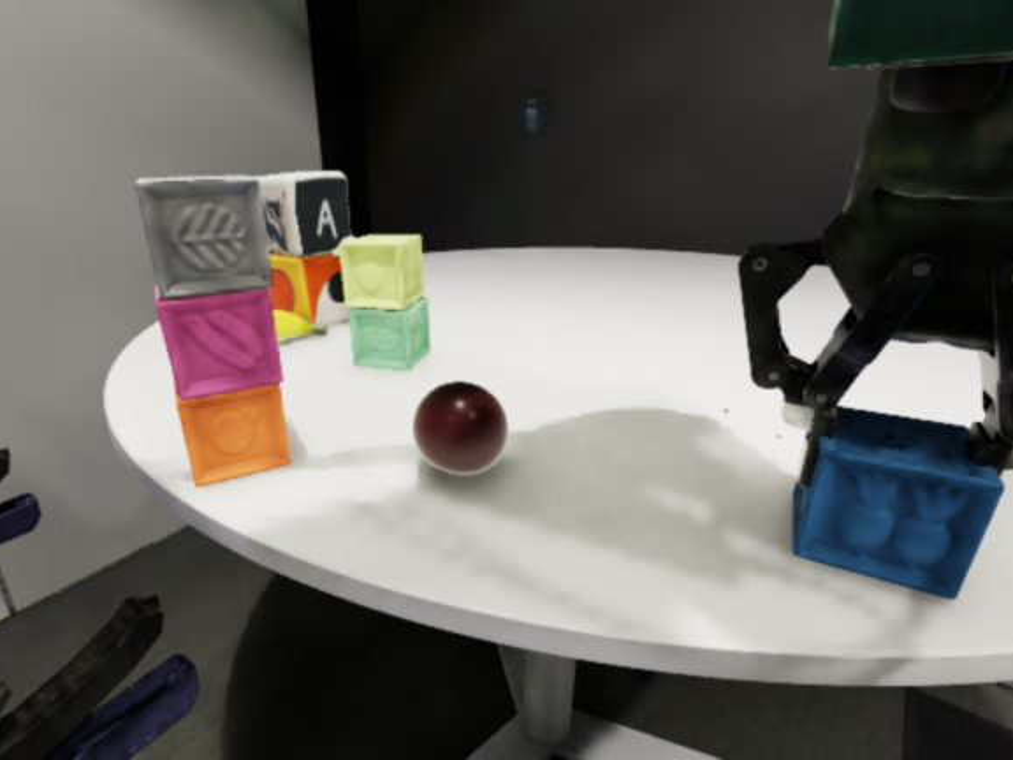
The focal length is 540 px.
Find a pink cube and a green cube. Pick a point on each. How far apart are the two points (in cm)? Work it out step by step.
Pink cube: at (224, 343), depth: about 28.4 cm
Green cube: at (377, 329), depth: about 46.4 cm
Gap across the image: about 6.6 cm
Depth gap = 46.4 - 28.4 = 18.0 cm
Distance = sqrt(gap across the image^2 + depth gap^2) = sqrt(6.6^2 + 18.0^2) = 19.2 cm
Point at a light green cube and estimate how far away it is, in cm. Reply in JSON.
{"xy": [391, 261], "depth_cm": 43.7}
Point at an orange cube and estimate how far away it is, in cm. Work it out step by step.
Location: (240, 437)
Edge pixels: (183, 435), (284, 420)
Apparent size = sqrt((284 - 183)^2 + (435 - 420)^2) = 102 px
Actual size: about 5.3 cm
Depth = focal length * actual size / apparent size = 540 * 5.3 / 102 = 28.1 cm
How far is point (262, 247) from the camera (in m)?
0.275
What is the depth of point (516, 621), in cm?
21.2
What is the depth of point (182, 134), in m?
1.240
